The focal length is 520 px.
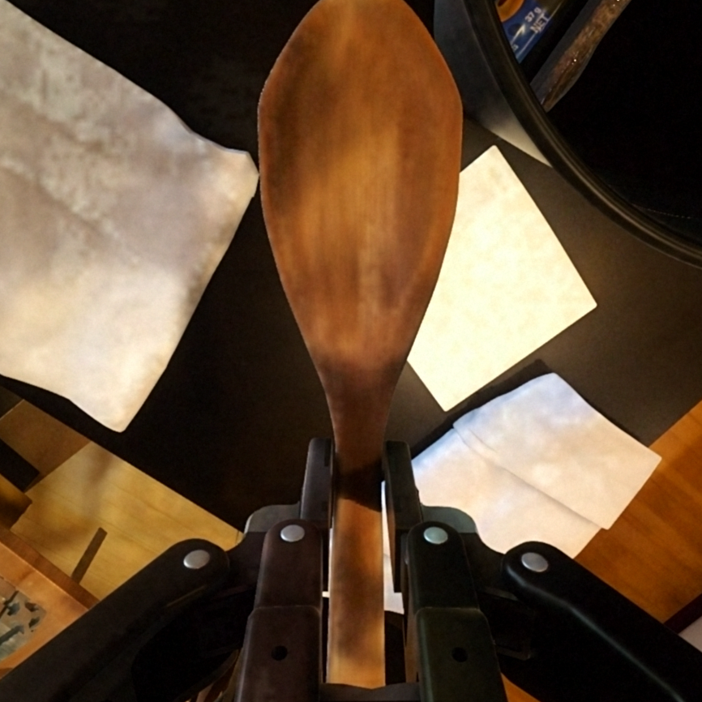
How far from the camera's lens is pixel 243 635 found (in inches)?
4.12

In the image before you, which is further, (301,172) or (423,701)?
(301,172)

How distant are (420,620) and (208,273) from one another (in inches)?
14.48

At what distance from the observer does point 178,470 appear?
0.49 m

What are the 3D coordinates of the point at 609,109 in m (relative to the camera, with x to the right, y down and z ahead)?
(0.196, -0.184, 0.397)

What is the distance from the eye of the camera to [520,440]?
471 mm

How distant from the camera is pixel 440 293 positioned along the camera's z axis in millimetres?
447

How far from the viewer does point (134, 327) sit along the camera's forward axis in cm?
42.7

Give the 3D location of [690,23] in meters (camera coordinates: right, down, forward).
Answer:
(0.231, -0.222, 0.356)

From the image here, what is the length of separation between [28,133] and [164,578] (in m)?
0.39

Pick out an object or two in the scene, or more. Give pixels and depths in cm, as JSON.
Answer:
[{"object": "wooden spoon", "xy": [344, 143], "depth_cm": 11.9}]

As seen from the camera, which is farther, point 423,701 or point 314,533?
point 314,533

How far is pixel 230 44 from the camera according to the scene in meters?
0.38

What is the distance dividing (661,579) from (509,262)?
5.221 ft

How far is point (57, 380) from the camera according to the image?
439 mm

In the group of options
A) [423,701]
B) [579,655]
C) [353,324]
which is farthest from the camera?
[353,324]

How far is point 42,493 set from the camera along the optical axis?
1.35m

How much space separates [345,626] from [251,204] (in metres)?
0.33
